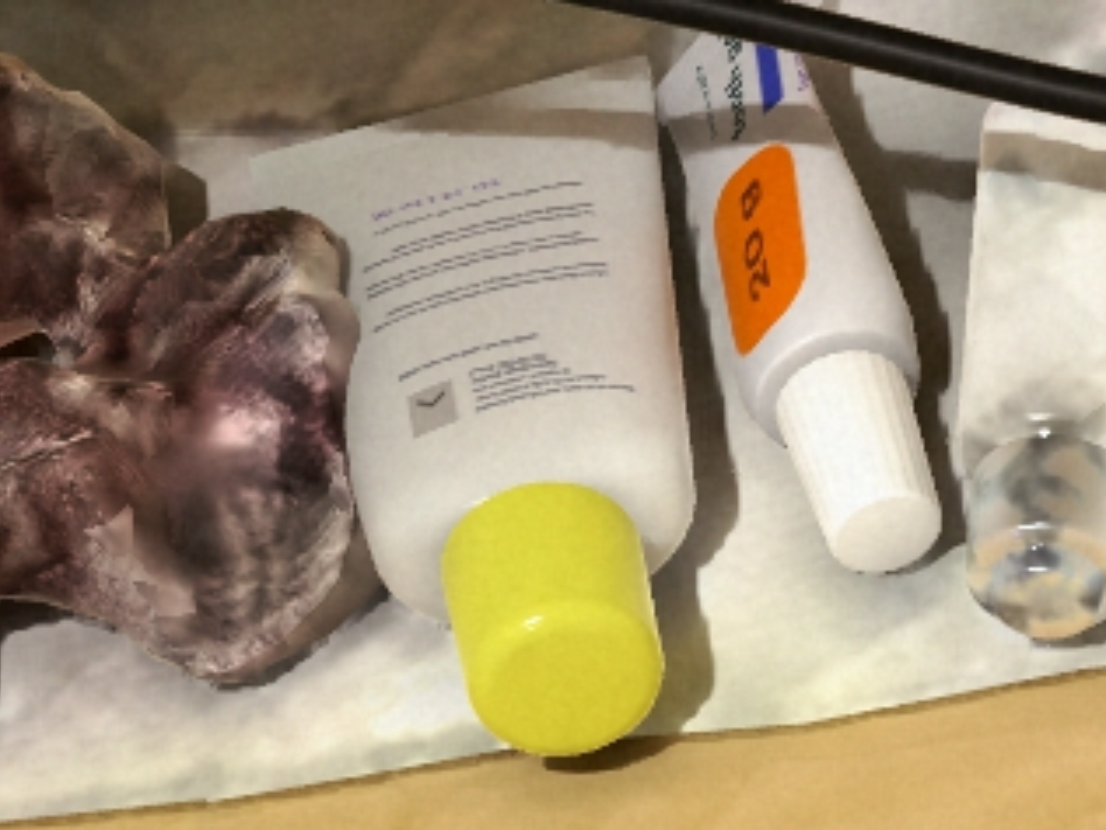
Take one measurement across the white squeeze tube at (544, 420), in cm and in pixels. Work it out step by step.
True span ≈ 4.2 cm
Edges: (350, 471), (682, 385)
Span in pixels = √((682 - 350)² + (471 - 385)²) = 343 px
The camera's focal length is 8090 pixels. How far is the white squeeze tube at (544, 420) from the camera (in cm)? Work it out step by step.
Depth = focal length · true span / span in pixels = 8090 · 4.2 / 343 = 99.1 cm
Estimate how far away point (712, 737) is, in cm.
98.0
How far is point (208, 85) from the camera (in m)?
1.072
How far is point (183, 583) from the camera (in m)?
0.991
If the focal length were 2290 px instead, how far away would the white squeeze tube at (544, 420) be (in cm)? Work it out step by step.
Depth = focal length · true span / span in pixels = 2290 · 4.2 / 343 = 28.0 cm
